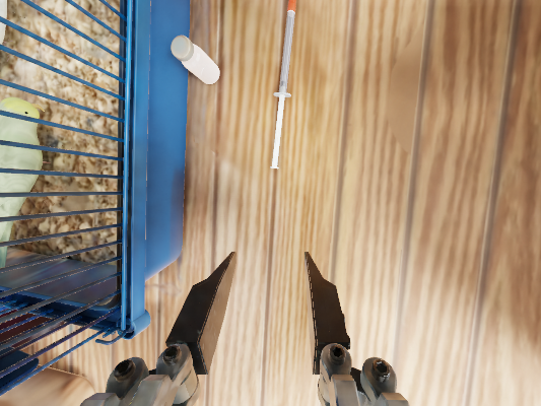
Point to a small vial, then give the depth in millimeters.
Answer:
(185,53), 214 millimeters

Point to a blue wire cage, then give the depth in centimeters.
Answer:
(140, 163), 19.3 centimeters

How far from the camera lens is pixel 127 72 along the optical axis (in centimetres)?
17.9

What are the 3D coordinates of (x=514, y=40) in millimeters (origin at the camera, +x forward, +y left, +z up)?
(185, -211, 141)

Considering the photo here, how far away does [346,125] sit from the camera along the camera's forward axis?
0.748ft

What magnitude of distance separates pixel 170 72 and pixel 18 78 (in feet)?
0.752

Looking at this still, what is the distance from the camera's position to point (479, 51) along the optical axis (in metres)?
0.193

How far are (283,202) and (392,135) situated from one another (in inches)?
4.97

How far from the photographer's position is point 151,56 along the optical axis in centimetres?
21.6

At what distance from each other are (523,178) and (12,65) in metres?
0.581

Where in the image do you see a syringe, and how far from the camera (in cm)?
[275, 153], 24.1 cm

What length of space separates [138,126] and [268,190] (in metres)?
0.127

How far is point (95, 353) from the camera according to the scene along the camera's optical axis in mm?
336

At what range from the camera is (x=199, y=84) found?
0.270 m

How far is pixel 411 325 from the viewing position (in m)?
0.222

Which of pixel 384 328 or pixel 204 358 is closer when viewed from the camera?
pixel 204 358

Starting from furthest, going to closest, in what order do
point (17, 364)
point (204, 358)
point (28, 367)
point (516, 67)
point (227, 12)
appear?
point (227, 12)
point (516, 67)
point (28, 367)
point (17, 364)
point (204, 358)

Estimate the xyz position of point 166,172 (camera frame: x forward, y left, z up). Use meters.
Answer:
(0.249, 0.104, 0.032)

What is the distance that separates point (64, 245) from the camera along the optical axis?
30.3 centimetres

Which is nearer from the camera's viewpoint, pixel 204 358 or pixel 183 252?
pixel 204 358
